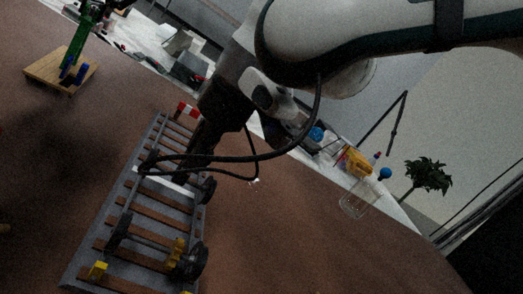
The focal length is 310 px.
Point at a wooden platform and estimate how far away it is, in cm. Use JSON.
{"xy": [52, 62], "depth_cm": 62.7}
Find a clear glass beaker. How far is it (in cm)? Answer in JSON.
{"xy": [355, 202], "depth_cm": 100.5}
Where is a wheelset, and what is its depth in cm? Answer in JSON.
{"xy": [195, 269], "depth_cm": 37.7}
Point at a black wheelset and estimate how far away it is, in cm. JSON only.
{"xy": [202, 195], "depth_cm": 50.3}
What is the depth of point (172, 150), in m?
0.663
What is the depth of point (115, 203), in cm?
45.0
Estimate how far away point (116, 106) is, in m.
0.690
